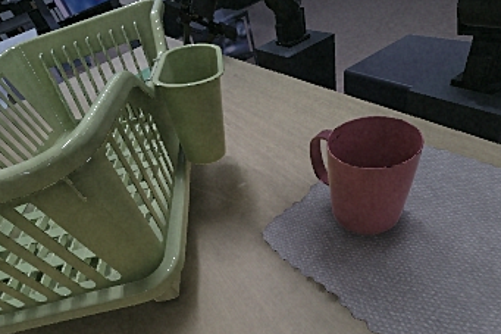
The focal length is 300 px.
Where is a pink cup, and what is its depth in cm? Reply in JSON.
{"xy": [370, 146], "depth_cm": 29.6}
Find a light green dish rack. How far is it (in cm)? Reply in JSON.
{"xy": [52, 234], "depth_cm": 34.4}
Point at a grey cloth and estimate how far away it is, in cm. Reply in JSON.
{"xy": [429, 281], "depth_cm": 24.9}
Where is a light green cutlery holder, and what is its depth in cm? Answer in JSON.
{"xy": [190, 109], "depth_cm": 28.7}
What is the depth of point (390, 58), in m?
0.804
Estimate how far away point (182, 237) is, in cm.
27.6
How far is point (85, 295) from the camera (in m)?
0.249
